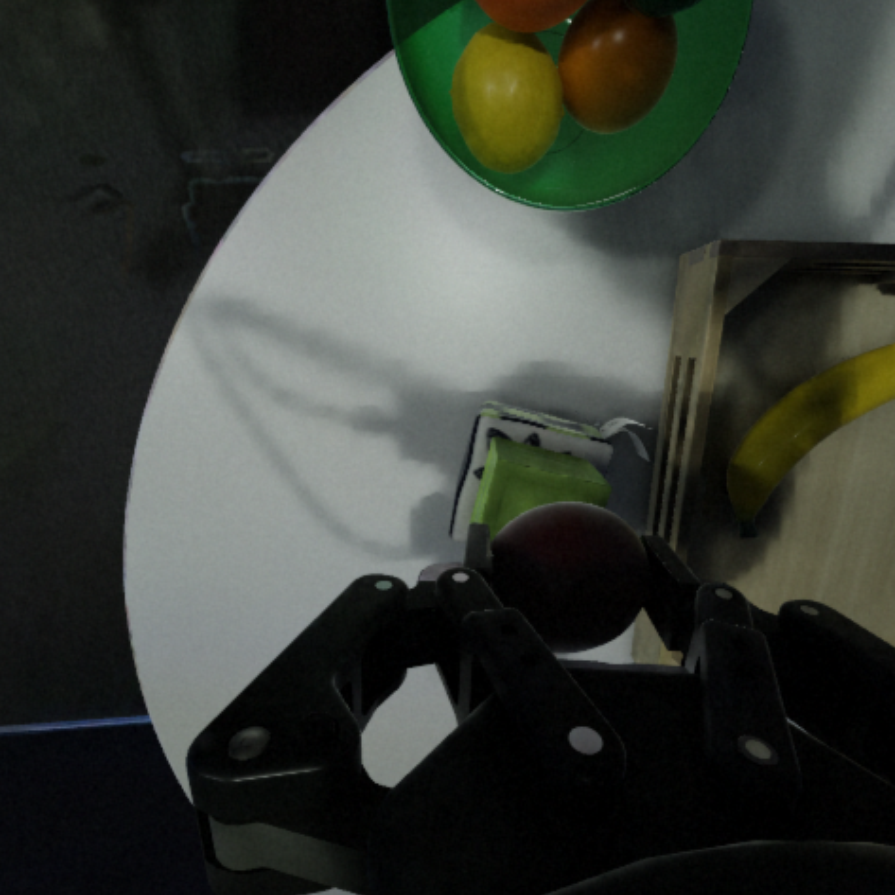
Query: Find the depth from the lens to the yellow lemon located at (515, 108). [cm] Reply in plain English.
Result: I'd estimate 22.9 centimetres.
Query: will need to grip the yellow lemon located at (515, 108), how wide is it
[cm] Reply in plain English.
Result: roughly 5.5 centimetres
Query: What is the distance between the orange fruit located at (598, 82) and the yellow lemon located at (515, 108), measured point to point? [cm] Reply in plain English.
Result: About 4.2 centimetres.
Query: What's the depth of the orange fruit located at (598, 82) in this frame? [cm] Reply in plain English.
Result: Depth: 23.0 centimetres.
